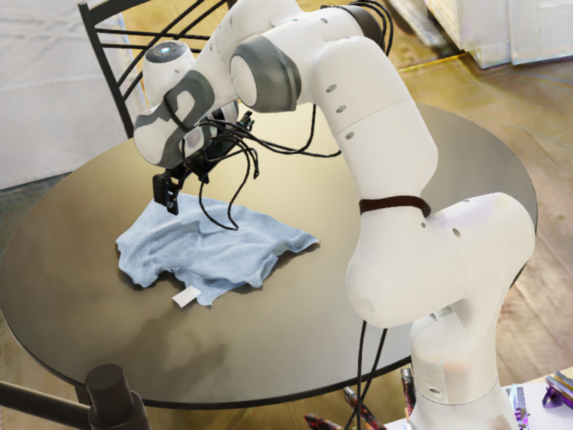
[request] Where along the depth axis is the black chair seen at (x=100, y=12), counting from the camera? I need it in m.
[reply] 3.19 m
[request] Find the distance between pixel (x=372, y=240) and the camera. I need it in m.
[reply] 1.43 m
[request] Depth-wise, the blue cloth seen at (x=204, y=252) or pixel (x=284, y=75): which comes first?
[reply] pixel (x=284, y=75)
